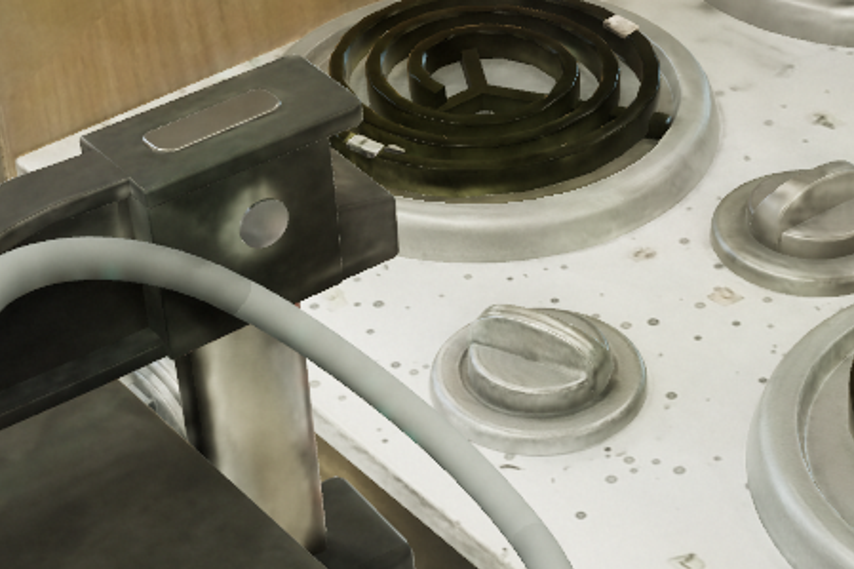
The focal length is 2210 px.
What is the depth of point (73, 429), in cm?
29.8
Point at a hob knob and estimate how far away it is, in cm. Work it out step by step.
Position in the image: (818, 198)
Endpoints: (804, 169), (804, 258)
Apparent size = 258 - 169 = 89 px
Actual size ≈ 2.4 cm
Depth = focal length · actual size / apparent size = 2210 · 2.4 / 89 = 59.6 cm
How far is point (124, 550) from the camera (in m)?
0.278
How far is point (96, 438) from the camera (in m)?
0.296
